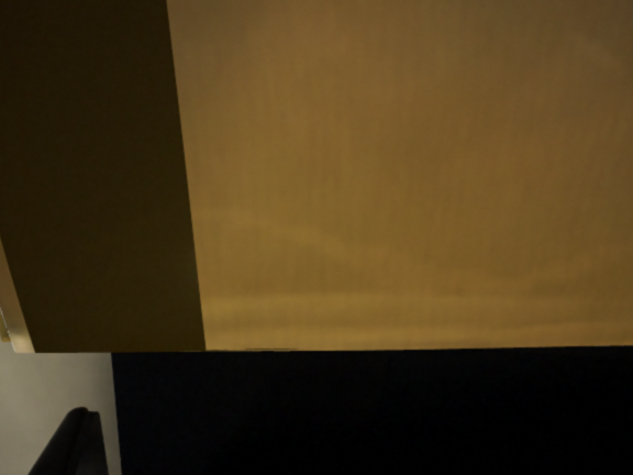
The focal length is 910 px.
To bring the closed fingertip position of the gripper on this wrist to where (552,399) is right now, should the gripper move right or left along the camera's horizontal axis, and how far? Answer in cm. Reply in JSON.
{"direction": "right", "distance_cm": 7.0}

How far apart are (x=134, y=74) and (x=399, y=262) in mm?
84

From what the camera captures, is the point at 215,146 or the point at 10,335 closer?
the point at 215,146

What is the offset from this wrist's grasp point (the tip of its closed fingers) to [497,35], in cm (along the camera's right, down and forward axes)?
(2.5, -6.7, 10.2)

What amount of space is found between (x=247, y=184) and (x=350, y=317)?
0.05 meters

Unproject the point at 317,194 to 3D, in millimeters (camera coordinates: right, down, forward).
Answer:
(0, -11, 225)

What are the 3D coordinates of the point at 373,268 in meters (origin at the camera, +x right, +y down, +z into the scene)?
(0.015, 0.008, 0.241)

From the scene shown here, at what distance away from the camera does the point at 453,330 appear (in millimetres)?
256

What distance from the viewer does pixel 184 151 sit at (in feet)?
0.71

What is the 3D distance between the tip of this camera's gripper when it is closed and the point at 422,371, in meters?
0.22

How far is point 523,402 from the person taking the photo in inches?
12.89

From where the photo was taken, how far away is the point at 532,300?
9.79 inches

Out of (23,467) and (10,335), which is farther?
(23,467)

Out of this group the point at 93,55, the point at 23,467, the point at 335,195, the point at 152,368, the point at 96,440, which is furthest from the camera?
the point at 23,467

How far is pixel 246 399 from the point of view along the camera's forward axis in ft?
1.07

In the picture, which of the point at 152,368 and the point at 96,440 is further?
the point at 152,368

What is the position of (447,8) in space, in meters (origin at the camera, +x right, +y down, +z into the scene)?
(0.028, -0.049, 0.194)

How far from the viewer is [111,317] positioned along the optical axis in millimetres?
249

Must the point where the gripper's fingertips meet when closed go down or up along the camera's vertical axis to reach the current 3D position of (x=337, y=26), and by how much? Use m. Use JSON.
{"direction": "up", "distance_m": 0.068}

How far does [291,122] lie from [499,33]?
51 mm

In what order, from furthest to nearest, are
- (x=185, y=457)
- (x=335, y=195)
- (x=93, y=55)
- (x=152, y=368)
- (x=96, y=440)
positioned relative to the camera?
(x=185, y=457) → (x=152, y=368) → (x=335, y=195) → (x=93, y=55) → (x=96, y=440)

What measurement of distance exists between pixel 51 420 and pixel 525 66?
24.1 cm

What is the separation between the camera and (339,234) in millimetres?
234

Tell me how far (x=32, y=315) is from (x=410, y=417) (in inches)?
5.81

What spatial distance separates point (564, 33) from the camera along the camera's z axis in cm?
19.8

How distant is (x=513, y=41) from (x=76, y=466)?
14.6cm

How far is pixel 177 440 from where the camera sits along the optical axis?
342mm
